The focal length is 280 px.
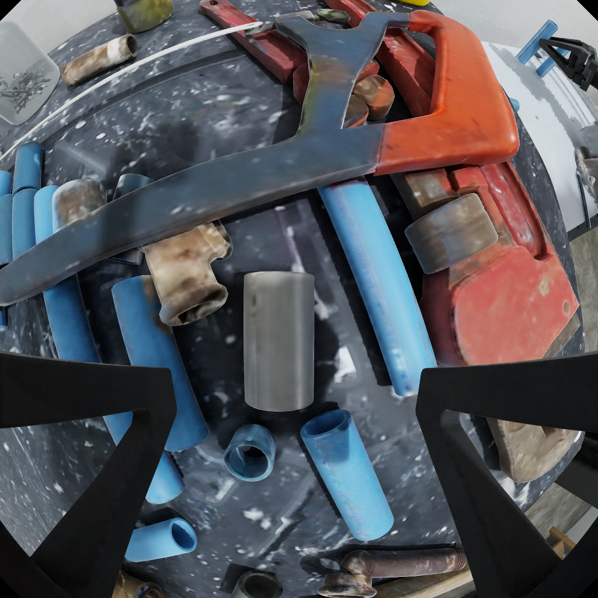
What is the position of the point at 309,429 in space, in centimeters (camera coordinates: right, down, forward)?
(0.4, 5.5, 10.9)

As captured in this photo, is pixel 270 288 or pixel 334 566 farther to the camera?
pixel 334 566

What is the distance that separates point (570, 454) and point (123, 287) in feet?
0.979

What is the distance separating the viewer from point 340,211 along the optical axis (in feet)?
0.336

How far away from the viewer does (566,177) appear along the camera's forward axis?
27.6 cm

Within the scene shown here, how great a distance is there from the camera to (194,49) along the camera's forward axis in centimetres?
12.5

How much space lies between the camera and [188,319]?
0.109m

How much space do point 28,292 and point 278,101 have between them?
155 millimetres

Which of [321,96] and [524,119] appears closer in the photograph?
[321,96]

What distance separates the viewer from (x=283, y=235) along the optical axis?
0.392 feet

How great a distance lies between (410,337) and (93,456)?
0.582 ft

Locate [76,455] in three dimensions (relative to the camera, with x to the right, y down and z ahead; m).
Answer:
(-0.134, 0.094, 0.113)

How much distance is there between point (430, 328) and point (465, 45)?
15.8 cm

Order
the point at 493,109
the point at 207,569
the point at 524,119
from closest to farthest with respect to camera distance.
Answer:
the point at 493,109
the point at 207,569
the point at 524,119

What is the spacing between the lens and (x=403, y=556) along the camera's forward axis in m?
0.102

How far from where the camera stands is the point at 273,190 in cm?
8.5

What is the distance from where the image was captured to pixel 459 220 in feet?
0.285
